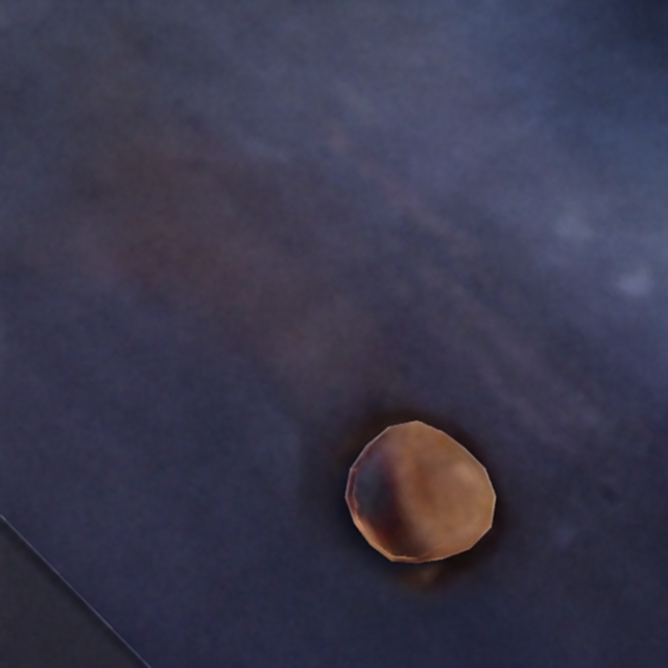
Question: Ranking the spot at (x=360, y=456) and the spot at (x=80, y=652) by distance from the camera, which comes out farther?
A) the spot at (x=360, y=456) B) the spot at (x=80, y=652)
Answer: A) the spot at (x=360, y=456)

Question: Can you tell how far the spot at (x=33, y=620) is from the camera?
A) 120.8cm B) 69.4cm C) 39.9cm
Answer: C) 39.9cm

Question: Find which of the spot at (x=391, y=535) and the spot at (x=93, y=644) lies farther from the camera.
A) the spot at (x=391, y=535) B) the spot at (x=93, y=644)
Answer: A) the spot at (x=391, y=535)

